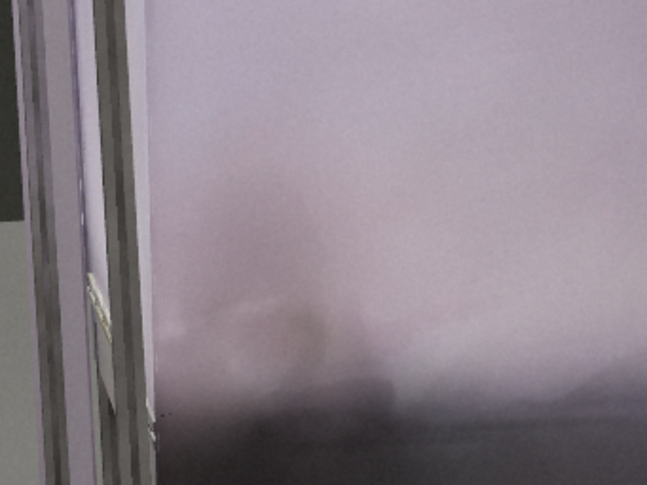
| point (361, 67) camera range (feet) | 13 |
| point (215, 114) z distance from camera (feet) | 13 |
| distance from camera to point (463, 374) (feet) | 13 |
| distance camera to point (602, 86) (feet) | 13 |
| distance from point (215, 114) to point (327, 425) (feet) | 1 |
| point (327, 425) camera depth (feet) | 13 |
